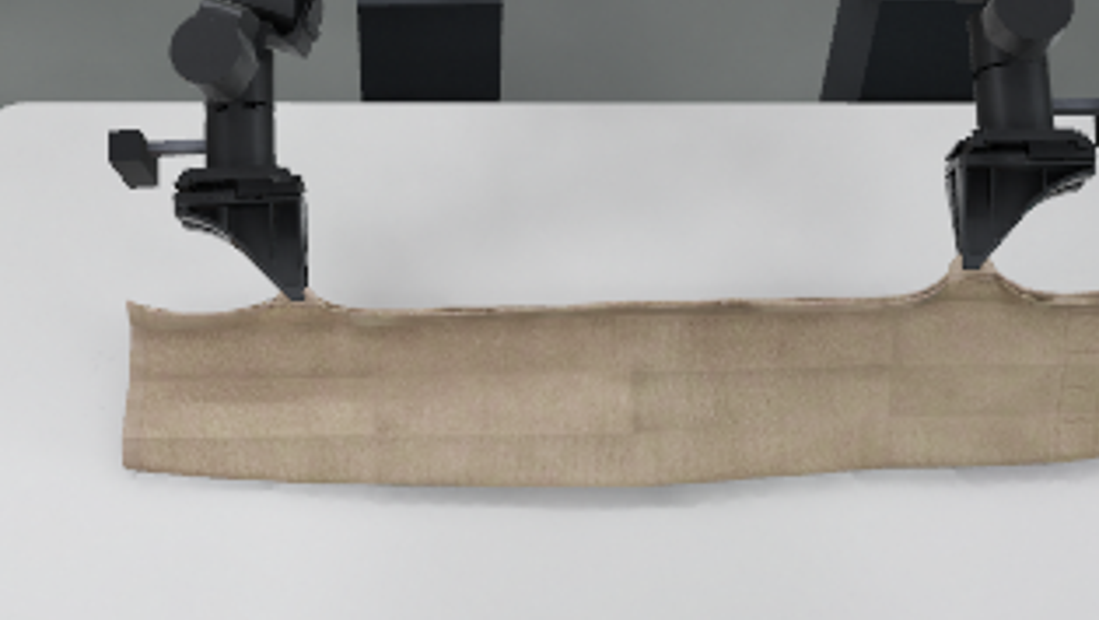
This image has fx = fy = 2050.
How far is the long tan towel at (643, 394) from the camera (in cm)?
159.6
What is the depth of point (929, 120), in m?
1.846
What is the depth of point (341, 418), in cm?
160.2
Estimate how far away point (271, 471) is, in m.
1.608
